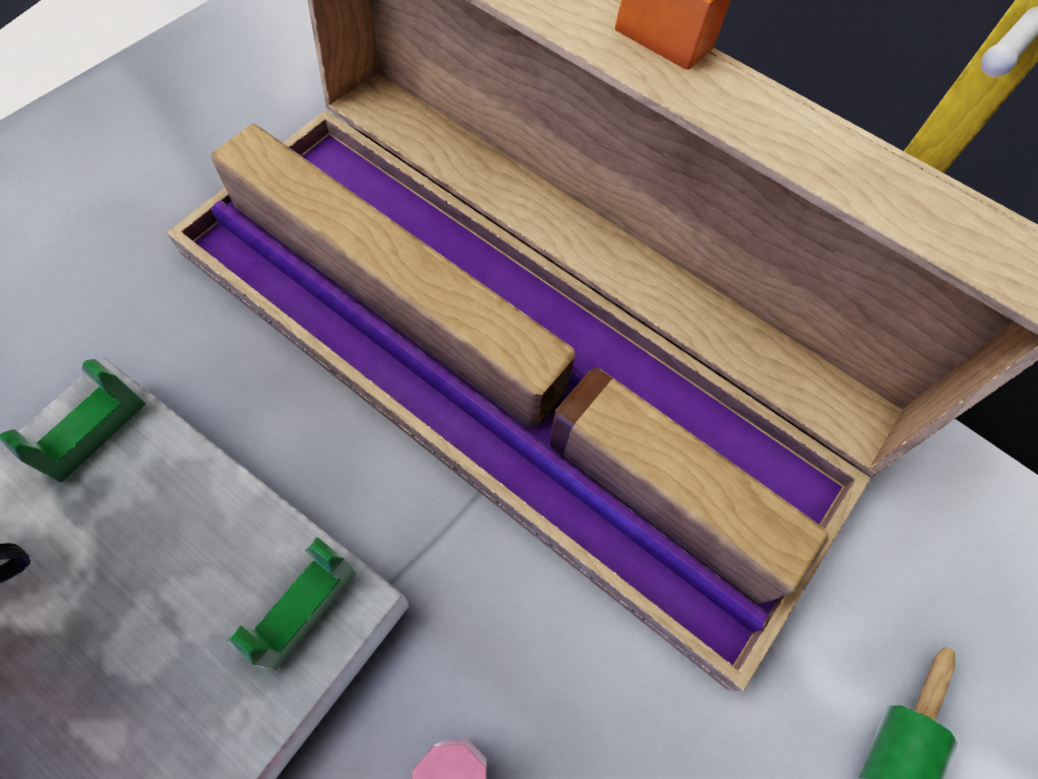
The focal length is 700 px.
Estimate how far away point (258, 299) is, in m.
0.254
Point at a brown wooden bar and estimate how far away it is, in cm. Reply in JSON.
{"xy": [393, 267], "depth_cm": 23.0}
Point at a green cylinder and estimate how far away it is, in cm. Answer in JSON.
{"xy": [892, 746], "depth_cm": 20.0}
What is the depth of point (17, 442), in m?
0.194
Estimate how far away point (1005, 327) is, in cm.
20.0
